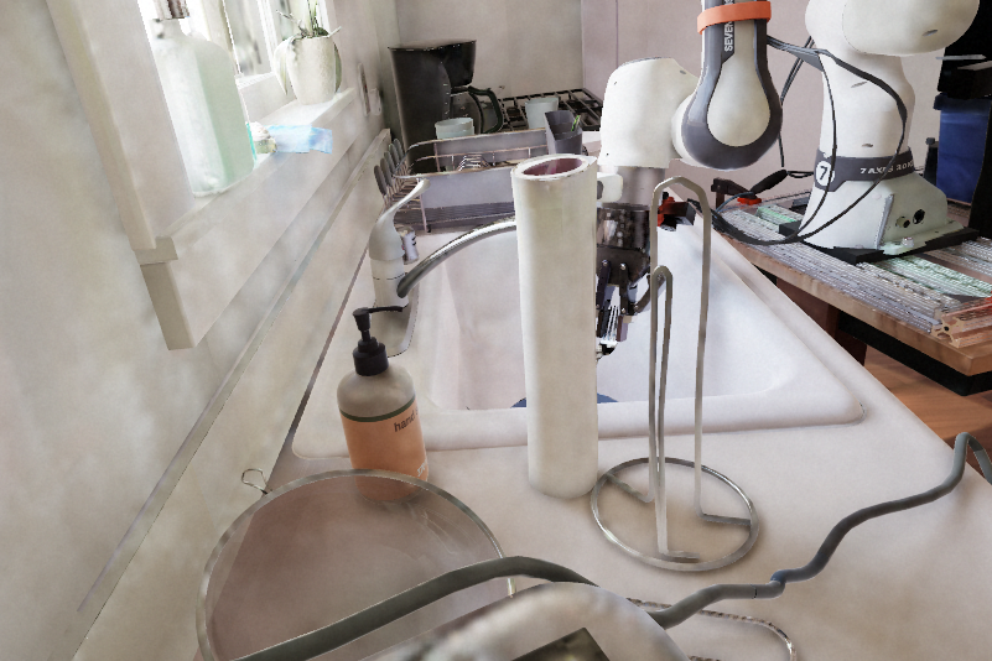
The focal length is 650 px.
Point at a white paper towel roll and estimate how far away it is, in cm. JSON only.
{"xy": [551, 348], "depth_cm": 49.3}
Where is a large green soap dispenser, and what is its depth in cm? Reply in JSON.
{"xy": [193, 67], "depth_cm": 55.1}
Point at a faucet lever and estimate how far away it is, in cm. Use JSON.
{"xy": [385, 238], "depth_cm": 84.8}
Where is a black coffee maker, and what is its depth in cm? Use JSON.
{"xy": [426, 100], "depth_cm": 157.4}
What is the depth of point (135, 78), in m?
0.482
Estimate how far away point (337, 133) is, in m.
1.155
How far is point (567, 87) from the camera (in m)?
2.566
